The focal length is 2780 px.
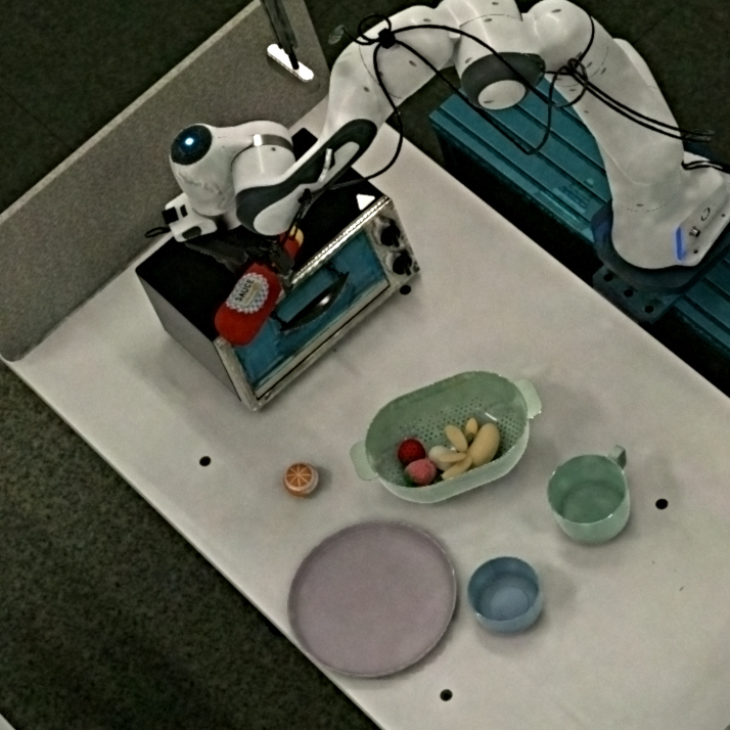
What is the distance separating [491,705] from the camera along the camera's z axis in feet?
13.87

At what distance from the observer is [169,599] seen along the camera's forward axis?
511.5 centimetres

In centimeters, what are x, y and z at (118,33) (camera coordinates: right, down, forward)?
(-51.9, -69.8, 585.2)

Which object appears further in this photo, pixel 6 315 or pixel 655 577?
pixel 6 315

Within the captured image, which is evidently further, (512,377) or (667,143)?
(512,377)

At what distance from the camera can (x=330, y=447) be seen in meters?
4.53

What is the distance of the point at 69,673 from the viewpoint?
199.96 inches

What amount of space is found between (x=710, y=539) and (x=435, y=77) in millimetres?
1618

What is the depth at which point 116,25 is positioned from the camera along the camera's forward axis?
5865mm

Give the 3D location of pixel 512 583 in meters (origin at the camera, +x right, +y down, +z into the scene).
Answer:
(0.229, 0.339, 4.324)

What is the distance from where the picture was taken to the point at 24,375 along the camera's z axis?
15.513ft

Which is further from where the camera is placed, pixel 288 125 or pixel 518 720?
pixel 288 125

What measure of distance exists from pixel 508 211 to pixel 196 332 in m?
0.68

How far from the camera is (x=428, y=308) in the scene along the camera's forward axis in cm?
462.6

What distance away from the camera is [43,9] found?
19.457 ft

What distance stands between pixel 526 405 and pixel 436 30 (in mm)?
715

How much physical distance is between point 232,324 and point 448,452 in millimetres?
403
